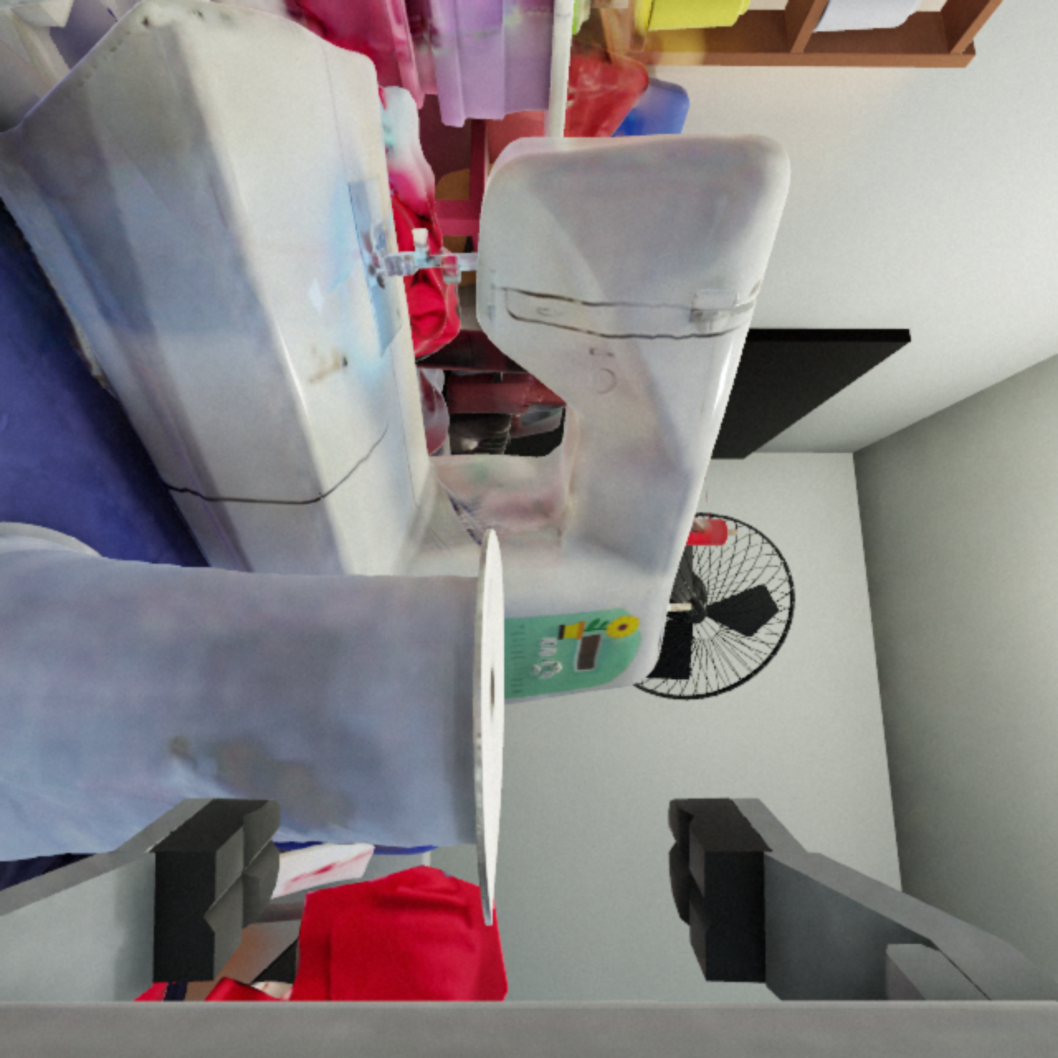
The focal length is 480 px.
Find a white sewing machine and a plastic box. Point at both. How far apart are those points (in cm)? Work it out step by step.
White sewing machine: pixel (285, 369), depth ≈ 20.2 cm
Plastic box: pixel (417, 23), depth ≈ 31.9 cm
Offset across the image ≈ 26.9 cm
Depth offset = 31.9 - 20.2 = 11.7 cm
Distance = √(offset across the image² + depth offset²) = √(26.9² + 11.7²) = 29.3 cm
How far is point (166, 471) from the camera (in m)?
0.240
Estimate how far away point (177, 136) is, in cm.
15.1
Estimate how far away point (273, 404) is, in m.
0.207
